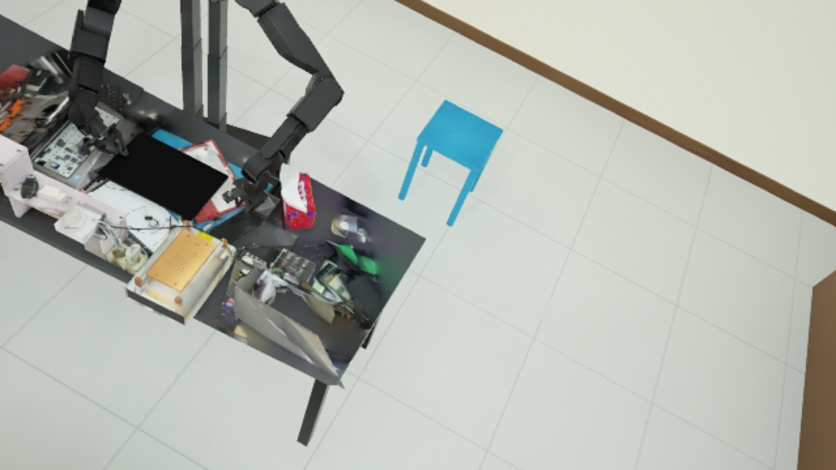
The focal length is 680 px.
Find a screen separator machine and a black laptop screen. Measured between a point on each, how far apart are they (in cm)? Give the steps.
Screen separator machine: at (182, 252), depth: about 200.1 cm
Black laptop screen: at (166, 175), depth: about 223.7 cm
Gap across the image: about 28.0 cm
Depth gap = 223.7 - 200.1 = 23.6 cm
Distance = sqrt(gap across the image^2 + depth gap^2) = sqrt(28.0^2 + 23.6^2) = 36.6 cm
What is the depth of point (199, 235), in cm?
208.6
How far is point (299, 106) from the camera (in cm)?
204.3
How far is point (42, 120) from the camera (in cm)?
219.1
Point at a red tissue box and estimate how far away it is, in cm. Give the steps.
Pixel: (295, 182)
Edge pixels: (293, 167), (302, 228)
Size in pixels = sqrt((302 - 293)^2 + (228 - 167)^2) = 62 px
True size: about 21.2 cm
Depth = focal length * true size / size in pixels = 680 * 21.2 / 62 = 232.5 cm
